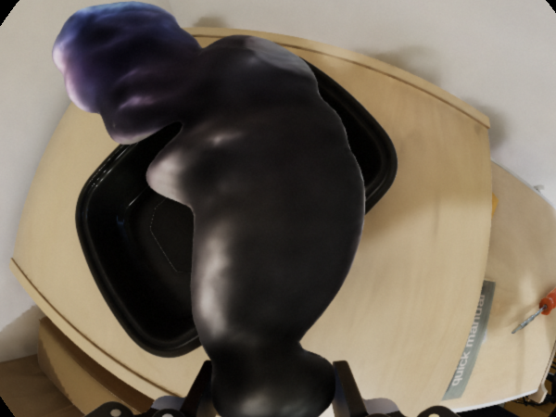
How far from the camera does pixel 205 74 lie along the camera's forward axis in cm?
9.9

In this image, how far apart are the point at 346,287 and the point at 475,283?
0.137 meters

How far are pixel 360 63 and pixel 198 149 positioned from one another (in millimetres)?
206

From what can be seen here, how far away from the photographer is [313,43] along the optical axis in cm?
20.8

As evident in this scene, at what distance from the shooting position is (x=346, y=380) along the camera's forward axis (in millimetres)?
73

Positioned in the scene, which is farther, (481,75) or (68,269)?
(481,75)

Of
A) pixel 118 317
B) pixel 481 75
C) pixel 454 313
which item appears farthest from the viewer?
pixel 481 75

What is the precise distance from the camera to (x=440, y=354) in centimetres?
14.4

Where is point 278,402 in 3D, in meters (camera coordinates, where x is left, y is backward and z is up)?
(0.000, -0.063, -0.069)

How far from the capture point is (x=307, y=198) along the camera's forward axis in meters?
0.093

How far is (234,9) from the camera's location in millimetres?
280

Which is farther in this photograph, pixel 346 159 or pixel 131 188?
pixel 131 188

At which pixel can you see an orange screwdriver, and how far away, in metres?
(514, 331), 0.156 metres

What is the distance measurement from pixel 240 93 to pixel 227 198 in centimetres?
5.1

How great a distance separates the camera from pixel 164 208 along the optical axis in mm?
172

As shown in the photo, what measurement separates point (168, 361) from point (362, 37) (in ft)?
1.479

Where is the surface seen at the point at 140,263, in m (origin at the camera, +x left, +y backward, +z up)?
(0.113, -0.165, -0.045)

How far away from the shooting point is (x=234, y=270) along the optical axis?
83mm
